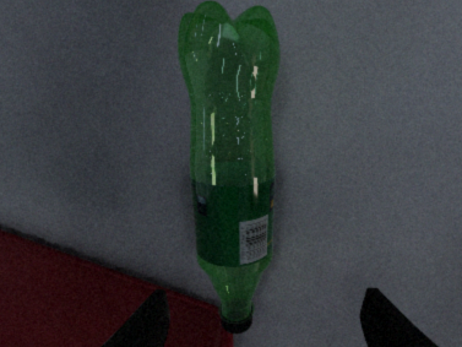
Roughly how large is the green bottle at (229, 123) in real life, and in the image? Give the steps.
Actual size ≈ 22.0 cm
Endpoints: (229, 13), (229, 322)
Size in the image = 322 - 13 = 309 px
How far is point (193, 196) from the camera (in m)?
0.184
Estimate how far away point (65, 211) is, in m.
0.265
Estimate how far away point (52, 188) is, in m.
0.257
